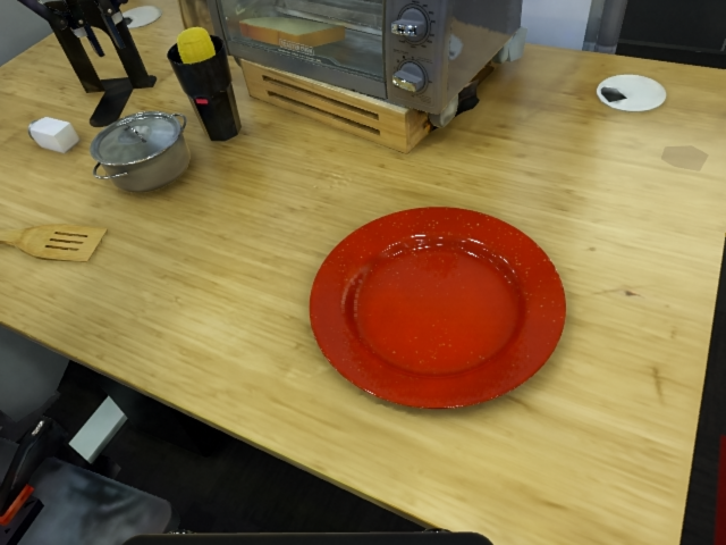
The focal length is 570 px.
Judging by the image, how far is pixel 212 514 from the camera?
1319 millimetres

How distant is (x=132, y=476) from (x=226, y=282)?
0.976 m

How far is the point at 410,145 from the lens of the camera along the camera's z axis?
77.1 centimetres

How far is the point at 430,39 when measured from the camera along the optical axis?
647 mm

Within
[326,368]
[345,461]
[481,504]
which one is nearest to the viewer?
[481,504]

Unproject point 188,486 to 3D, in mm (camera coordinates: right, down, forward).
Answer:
(-415, 510, 1370)

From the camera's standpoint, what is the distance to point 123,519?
0.588 meters

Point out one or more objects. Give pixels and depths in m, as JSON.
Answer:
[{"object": "black cup", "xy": [207, 97], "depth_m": 0.775}, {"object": "wooden slotted stand", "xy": [408, 131], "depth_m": 0.752}, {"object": "pot lid", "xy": [140, 133], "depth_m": 0.776}, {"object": "white grommet cover", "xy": [650, 91], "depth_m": 0.806}, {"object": "wooden slotted spatula", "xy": [25, 241], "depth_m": 0.728}, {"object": "silver metal container", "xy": [167, 166], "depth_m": 0.760}]

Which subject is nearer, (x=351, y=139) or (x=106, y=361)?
(x=106, y=361)

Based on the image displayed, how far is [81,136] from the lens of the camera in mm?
889

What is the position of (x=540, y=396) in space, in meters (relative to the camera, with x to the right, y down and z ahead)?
(0.162, 0.114, 0.526)

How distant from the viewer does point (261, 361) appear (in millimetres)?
583

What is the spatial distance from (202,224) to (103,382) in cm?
72.8

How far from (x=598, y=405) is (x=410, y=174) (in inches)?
14.64

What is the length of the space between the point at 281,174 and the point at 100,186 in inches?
10.15

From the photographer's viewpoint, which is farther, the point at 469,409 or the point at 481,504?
the point at 469,409

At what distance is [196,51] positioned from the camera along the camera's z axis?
29.19 inches

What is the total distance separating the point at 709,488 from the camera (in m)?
1.246
